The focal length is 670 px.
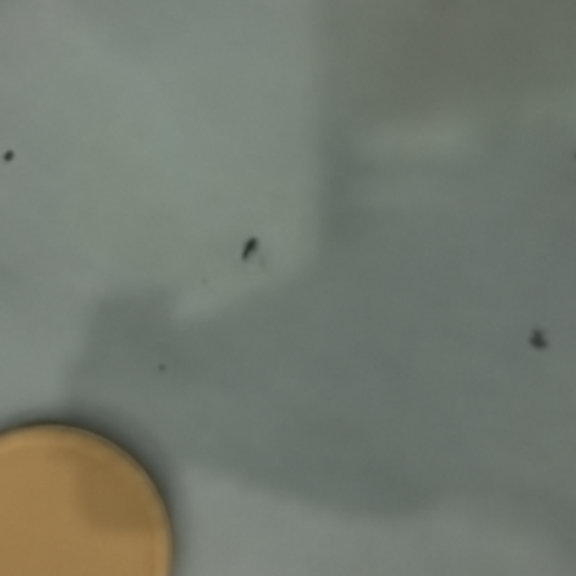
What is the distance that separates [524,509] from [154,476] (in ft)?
0.360

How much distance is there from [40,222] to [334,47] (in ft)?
0.346

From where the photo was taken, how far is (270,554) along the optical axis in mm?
191

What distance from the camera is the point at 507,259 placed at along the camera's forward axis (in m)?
0.208

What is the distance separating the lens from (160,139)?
0.690 ft

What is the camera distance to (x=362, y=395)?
19.9 cm

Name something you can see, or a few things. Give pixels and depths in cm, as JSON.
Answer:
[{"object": "wooden coaster", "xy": [52, 551], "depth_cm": 18.2}]

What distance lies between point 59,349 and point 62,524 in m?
0.051

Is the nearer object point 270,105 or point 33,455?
point 33,455

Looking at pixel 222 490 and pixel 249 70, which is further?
pixel 249 70

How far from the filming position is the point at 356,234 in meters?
0.207

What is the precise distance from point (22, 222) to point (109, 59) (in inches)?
2.26

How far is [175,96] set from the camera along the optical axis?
0.213 metres

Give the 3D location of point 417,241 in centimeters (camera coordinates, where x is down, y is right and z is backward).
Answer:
(-1.4, 3.9, -20.8)

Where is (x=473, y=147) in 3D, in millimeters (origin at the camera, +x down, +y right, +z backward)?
(-42, 56, -213)

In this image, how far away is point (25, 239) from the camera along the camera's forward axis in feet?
0.669

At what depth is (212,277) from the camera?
204 mm
